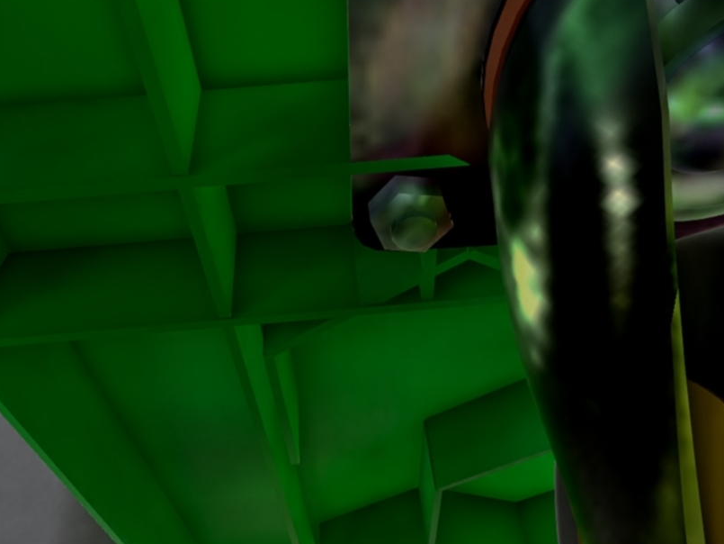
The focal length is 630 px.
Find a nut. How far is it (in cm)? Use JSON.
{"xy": [394, 192], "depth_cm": 10.3}
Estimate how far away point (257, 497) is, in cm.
25.4
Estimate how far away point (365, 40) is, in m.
0.09
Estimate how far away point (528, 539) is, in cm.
26.6
